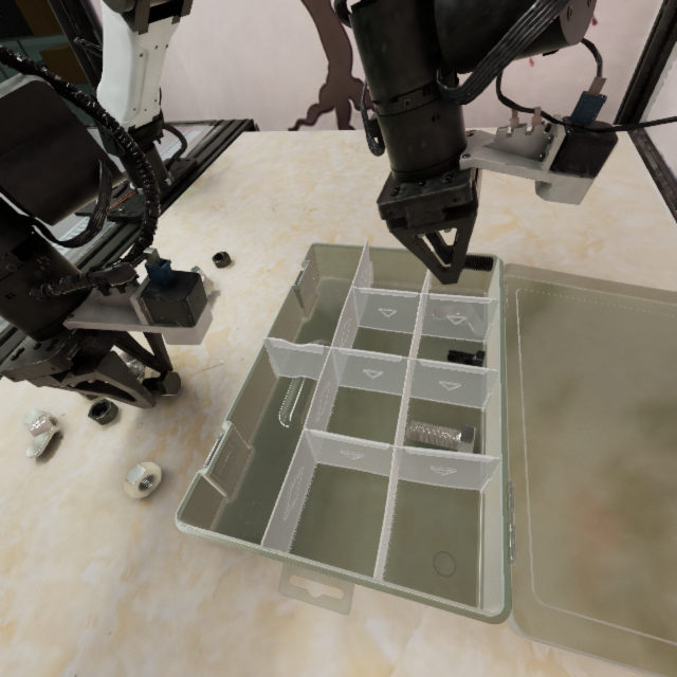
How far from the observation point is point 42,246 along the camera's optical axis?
0.826 feet

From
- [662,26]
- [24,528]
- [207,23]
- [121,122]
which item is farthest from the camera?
[207,23]

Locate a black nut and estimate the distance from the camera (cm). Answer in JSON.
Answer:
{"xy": [109, 417], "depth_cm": 34.2}

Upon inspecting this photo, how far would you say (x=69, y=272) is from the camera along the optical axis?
0.869 feet

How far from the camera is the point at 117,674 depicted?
22.6cm

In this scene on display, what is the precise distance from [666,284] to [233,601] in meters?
0.484

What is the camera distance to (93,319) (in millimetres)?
256

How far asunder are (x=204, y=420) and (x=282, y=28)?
2.453ft

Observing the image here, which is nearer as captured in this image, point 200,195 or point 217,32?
point 200,195

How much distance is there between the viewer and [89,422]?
34.8cm

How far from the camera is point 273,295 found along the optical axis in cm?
43.6

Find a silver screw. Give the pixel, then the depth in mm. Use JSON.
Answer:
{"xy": [453, 439], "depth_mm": 278}

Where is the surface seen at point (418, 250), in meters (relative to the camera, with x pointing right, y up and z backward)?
(0.066, 0.073, -0.308)

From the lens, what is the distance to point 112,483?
1.004 feet

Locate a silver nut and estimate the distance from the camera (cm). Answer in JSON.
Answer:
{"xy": [152, 471], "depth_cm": 29.1}

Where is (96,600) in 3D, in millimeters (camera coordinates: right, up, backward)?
(-164, -178, -253)

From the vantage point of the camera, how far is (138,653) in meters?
0.232

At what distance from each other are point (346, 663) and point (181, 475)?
17.7 centimetres

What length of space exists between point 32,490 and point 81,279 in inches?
8.08

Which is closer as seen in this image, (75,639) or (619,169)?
(75,639)
